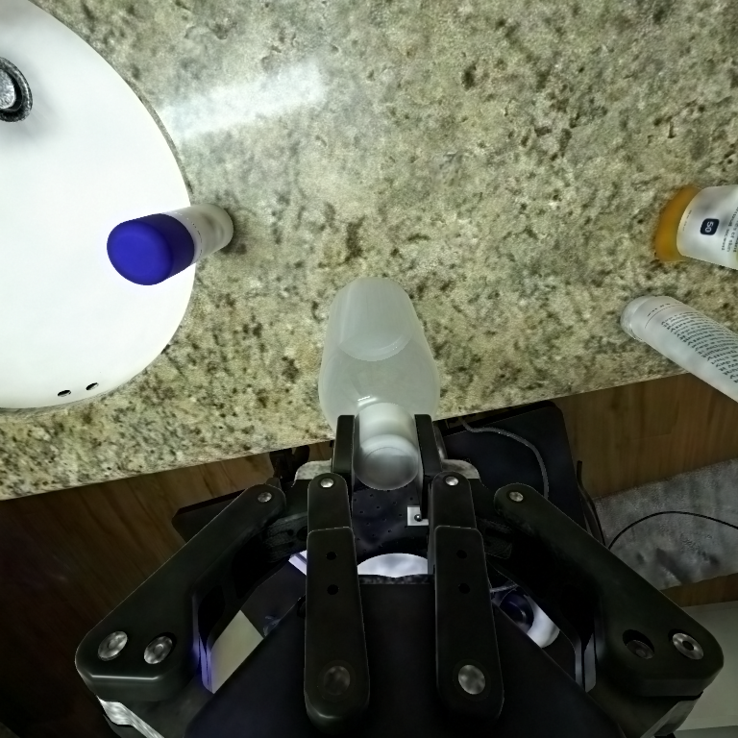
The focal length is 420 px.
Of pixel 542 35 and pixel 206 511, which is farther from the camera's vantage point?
pixel 206 511

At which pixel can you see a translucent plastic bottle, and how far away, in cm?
(381,361), 17.7 cm

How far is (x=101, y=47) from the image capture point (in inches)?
11.10

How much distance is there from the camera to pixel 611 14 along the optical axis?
27.1 cm

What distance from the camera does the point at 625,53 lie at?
28.0 cm

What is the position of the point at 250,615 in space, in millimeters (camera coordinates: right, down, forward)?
(-212, 441, 743)

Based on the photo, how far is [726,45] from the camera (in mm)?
277

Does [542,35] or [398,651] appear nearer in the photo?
[398,651]

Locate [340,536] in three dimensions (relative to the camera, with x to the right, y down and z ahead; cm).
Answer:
(-0.7, 4.3, 10.6)

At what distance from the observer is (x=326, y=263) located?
345mm

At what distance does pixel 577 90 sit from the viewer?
0.949 ft

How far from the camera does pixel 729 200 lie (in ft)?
0.87

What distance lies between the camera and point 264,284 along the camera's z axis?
0.35 metres

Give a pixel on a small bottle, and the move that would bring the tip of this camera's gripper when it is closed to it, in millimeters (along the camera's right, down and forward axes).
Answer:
[211,224], offset (-116, -128, 115)

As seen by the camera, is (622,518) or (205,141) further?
(622,518)

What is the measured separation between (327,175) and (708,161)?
28.4 centimetres

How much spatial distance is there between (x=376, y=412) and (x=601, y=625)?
9.5cm

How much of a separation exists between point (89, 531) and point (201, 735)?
6.701 feet

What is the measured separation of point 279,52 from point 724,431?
1774 millimetres
